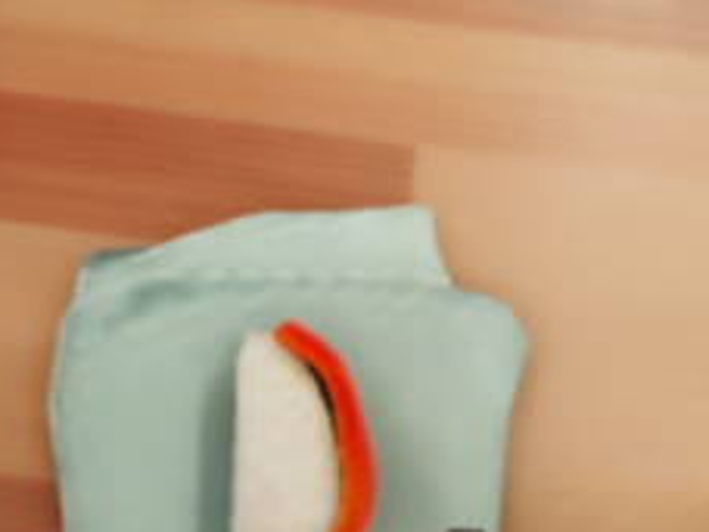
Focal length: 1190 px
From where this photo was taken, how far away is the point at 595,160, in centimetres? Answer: about 28.7 centimetres
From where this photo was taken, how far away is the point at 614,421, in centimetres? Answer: about 28.1 centimetres
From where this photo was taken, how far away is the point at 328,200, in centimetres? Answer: about 28.1 centimetres
